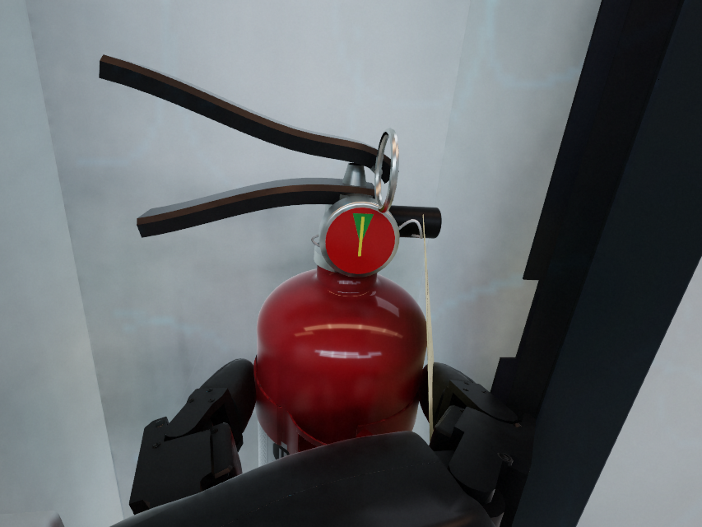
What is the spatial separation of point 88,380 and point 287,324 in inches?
8.40

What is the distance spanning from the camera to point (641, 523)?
247 mm

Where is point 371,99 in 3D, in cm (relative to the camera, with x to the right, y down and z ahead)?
(1.2, -9.9, 22.8)

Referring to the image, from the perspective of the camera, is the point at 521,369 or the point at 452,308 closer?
the point at 521,369

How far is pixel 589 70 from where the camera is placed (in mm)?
109

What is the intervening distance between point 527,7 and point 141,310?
11.03 inches

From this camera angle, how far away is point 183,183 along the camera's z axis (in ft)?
0.765

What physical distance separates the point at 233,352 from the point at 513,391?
0.666 ft

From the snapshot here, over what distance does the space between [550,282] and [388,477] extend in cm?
8.7

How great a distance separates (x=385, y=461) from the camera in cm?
8.4

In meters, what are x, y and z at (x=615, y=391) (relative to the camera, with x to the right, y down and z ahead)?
(0.091, 0.044, 0.133)

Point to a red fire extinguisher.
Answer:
(365, 329)

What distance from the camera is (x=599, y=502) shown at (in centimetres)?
23.4

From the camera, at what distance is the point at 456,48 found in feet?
0.731

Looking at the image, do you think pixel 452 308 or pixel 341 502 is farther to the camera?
pixel 452 308

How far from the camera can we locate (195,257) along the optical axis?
25.2 cm

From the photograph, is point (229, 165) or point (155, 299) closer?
point (229, 165)

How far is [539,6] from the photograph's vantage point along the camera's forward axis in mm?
151
